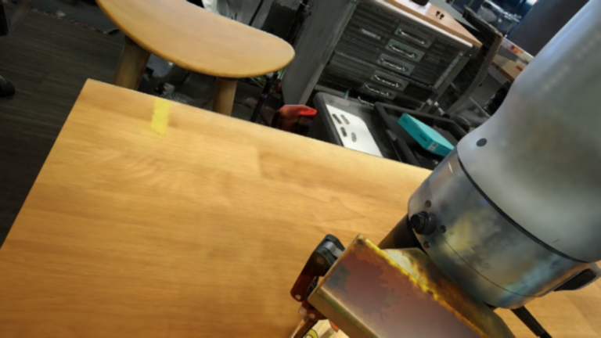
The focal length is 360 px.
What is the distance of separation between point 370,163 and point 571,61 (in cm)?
60.1

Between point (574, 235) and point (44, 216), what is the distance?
0.44 metres

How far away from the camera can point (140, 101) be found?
22.44 inches

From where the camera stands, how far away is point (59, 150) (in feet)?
1.44

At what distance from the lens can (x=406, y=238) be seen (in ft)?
0.71

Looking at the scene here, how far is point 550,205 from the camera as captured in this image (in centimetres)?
15.5

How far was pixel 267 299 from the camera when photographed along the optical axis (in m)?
0.41

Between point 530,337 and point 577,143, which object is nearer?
point 577,143

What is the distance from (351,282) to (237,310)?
0.881 ft

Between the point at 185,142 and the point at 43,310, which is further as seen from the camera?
the point at 185,142

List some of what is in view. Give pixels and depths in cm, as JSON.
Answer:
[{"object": "stool", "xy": [230, 41], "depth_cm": 80.8}]

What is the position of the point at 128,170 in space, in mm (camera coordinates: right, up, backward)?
(-222, -2, -462)

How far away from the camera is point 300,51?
75.33 inches

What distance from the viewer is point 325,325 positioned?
40.8 cm

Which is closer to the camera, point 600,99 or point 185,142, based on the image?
point 600,99

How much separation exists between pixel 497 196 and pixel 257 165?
445 millimetres

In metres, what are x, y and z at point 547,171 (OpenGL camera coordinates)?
(0.106, -0.001, -0.153)

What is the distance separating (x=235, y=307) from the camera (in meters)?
0.39
